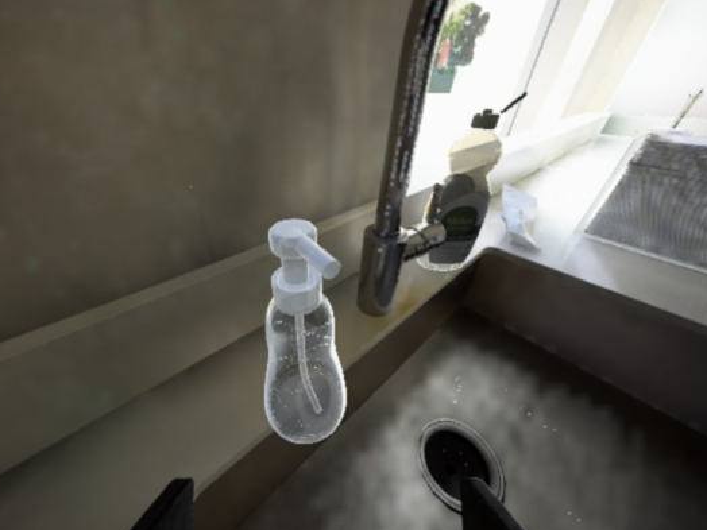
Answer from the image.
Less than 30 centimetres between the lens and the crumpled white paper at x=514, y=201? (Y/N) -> N
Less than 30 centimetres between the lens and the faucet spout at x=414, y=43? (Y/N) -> Y
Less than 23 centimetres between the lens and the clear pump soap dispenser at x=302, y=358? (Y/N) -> Y
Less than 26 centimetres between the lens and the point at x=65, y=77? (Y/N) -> Y
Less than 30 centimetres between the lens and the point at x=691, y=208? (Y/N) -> N
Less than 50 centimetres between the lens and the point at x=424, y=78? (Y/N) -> Y
